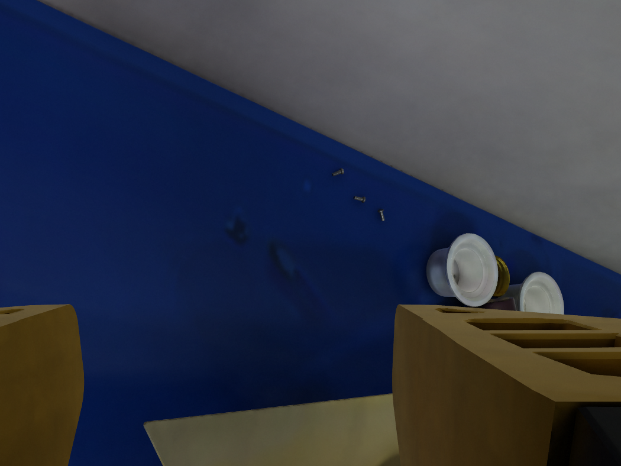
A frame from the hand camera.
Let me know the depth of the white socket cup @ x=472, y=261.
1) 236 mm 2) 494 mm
2

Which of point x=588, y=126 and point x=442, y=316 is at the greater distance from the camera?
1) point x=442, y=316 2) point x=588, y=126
2

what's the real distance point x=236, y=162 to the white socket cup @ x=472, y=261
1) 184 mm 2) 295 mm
1

